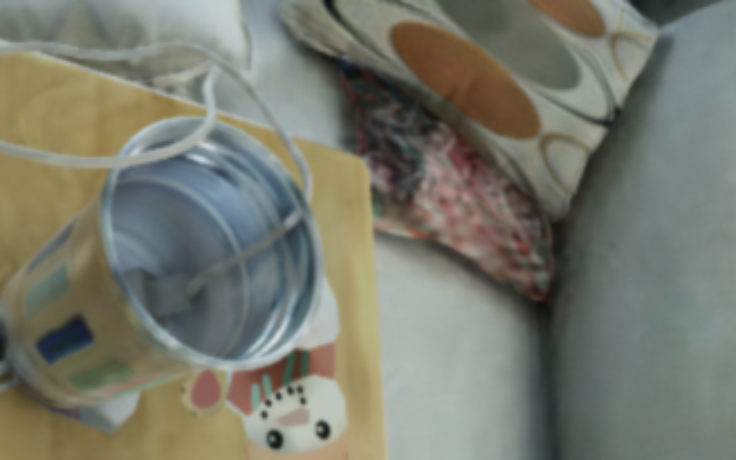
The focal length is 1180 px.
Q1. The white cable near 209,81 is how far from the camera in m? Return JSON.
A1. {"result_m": 0.47}

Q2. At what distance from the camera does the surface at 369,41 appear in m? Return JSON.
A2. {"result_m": 1.42}

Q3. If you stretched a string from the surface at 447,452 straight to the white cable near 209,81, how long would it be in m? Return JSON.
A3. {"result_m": 0.95}

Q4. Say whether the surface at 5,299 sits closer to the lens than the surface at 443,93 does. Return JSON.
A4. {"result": true}

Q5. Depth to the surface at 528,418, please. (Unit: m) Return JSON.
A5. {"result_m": 1.48}

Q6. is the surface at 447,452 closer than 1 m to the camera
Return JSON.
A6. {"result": false}

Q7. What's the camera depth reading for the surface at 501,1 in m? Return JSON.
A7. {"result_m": 1.47}

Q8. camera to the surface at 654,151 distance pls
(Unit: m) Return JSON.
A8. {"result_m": 1.53}

